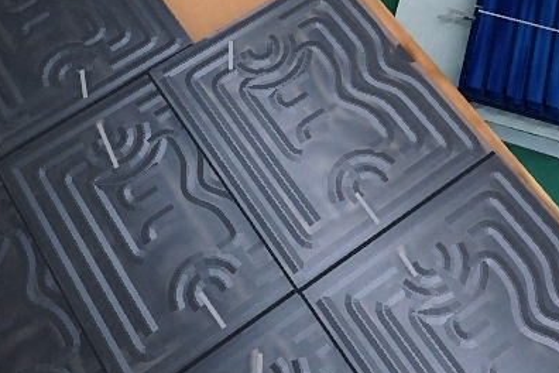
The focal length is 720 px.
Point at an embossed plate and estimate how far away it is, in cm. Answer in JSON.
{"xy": [314, 93], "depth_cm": 21.4}
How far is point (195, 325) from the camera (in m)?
0.187
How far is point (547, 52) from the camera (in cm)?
26.4
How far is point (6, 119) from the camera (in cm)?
21.4
